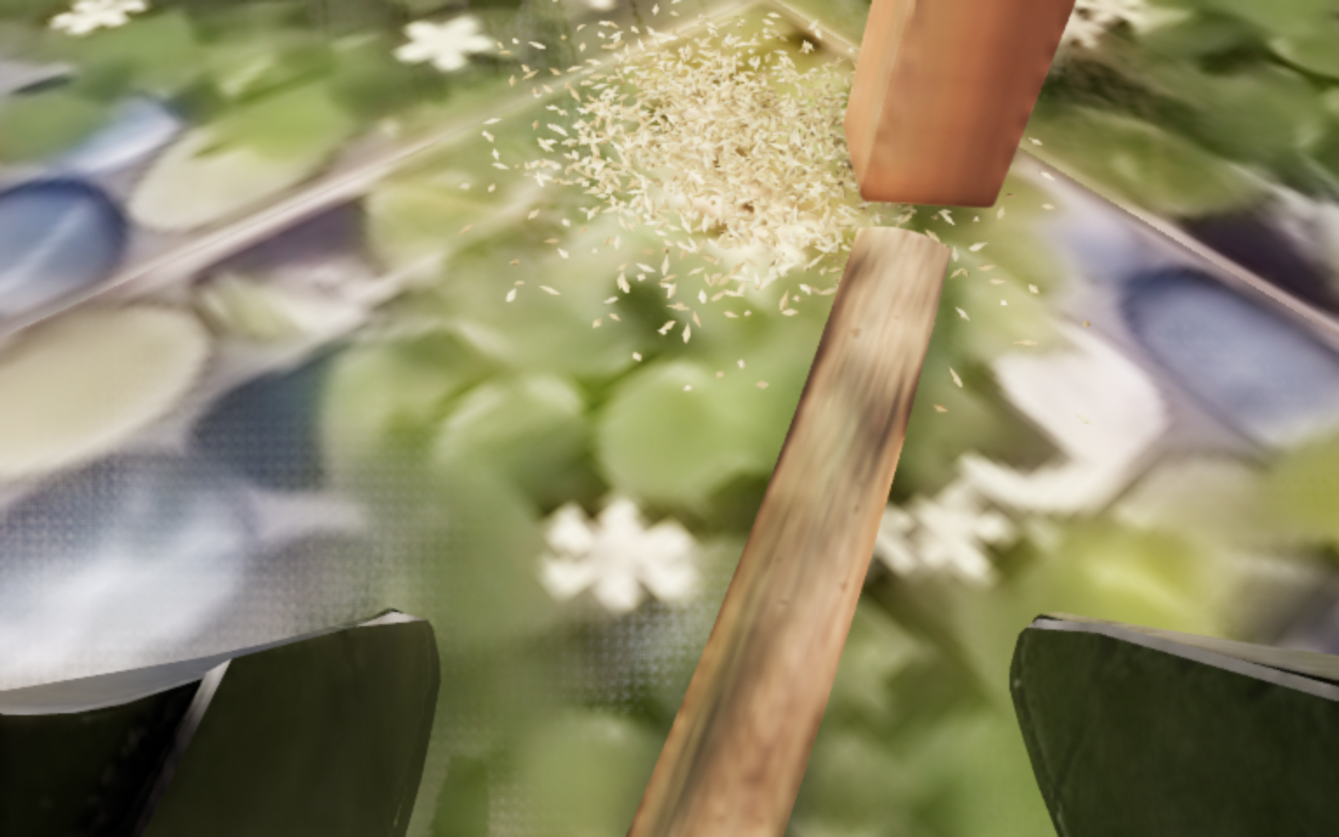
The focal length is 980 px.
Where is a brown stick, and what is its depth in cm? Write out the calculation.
Position in the image: (802, 555)
Edge pixels: (752, 526), (866, 570)
Span in pixels = √((866 − 752)² + (570 − 526)²) = 122 px
Physical span ≈ 1.8 cm
Depth = focal length × physical span ÷ span in pixels = 980 × 1.8 ÷ 122 = 14.5 cm
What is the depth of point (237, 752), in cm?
6.9
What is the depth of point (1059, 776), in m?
0.108
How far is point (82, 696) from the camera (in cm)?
6.3
